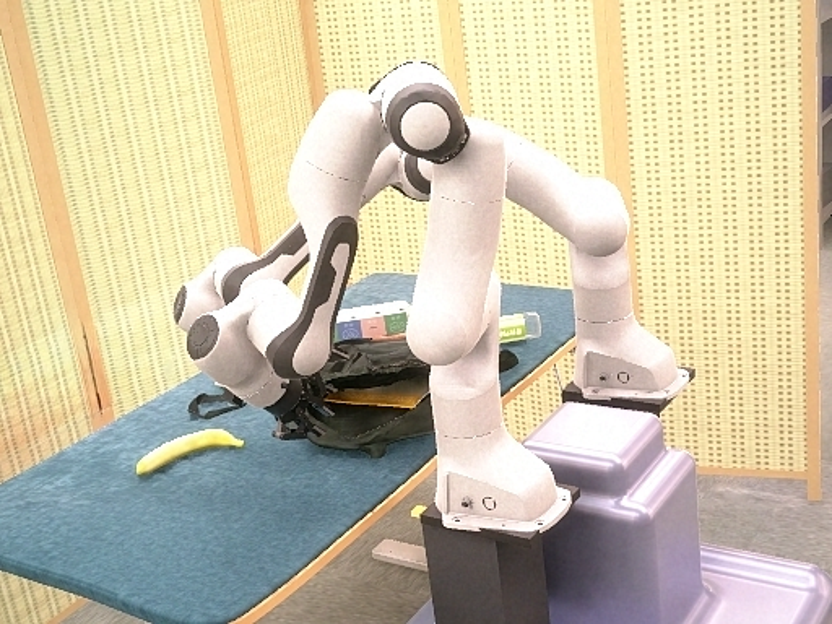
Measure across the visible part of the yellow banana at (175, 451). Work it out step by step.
Physical size ≈ 17.8 cm
Edges: (139, 462), (232, 435)
Size in pixels = √((232 − 139)² + (462 − 435)²) = 97 px
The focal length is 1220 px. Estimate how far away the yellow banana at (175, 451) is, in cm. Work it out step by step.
Depth = focal length × physical size / size in pixels = 1220 × 17.8 / 97 = 223.9 cm
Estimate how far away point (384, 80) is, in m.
1.77
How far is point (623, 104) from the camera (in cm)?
304.7
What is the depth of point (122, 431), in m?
2.46
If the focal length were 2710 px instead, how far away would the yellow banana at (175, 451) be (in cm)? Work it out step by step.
Depth = focal length × physical size / size in pixels = 2710 × 17.8 / 97 = 497.3 cm
